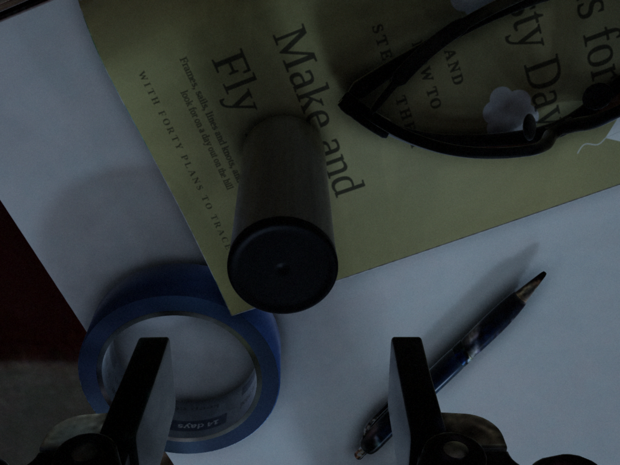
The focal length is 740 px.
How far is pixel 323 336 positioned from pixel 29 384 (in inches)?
25.31

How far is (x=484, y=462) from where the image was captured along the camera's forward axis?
0.135 metres

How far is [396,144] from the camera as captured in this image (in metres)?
0.278

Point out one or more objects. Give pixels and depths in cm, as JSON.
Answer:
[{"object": "dark cylinder", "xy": [274, 256], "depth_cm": 20.7}, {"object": "blue pen", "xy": [496, 322], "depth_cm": 34.9}]

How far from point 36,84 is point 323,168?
0.435 feet

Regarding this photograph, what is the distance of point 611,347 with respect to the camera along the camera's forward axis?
37.0 cm

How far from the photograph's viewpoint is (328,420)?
39.1cm

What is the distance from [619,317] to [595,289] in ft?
0.073

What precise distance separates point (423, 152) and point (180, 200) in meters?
0.095

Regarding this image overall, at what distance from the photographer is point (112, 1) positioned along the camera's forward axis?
25.5cm

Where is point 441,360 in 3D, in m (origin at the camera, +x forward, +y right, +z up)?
(0.365, 0.065, -0.063)

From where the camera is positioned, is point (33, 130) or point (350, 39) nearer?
point (350, 39)

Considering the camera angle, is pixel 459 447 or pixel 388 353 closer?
pixel 459 447

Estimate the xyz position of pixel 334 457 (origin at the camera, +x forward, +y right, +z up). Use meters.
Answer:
(0.405, 0.013, -0.123)

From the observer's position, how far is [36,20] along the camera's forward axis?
11.39 inches

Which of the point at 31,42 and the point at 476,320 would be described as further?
the point at 476,320

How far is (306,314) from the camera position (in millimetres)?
358

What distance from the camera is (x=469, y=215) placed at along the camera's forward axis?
292mm
